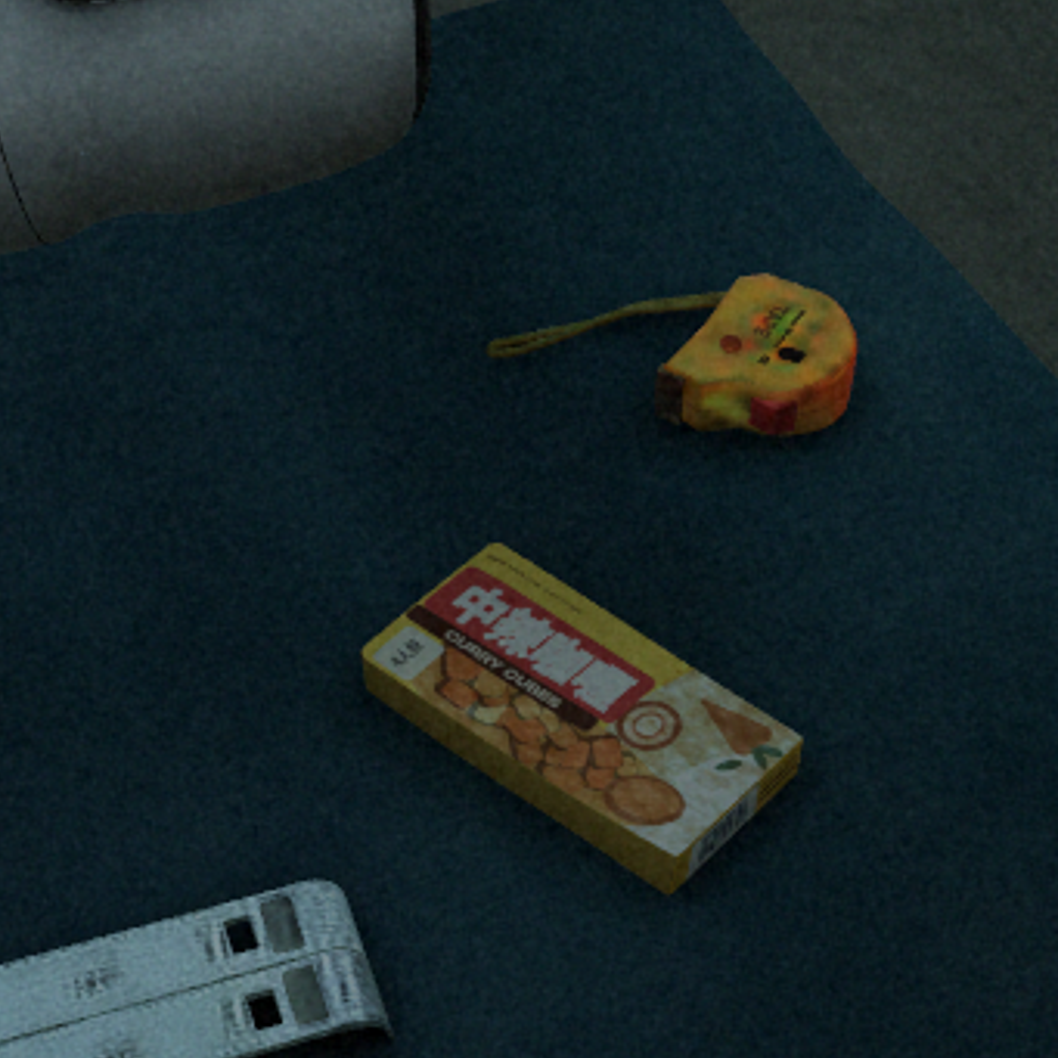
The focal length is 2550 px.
[INFO] length of the yellow food box: 15.6 centimetres.
[INFO] sensor-to-yellow food box distance: 95.3 centimetres.
[INFO] Euclidean the yellow food box at (591, 699)–the yellow tape measure at (795, 383): 18.3 centimetres.
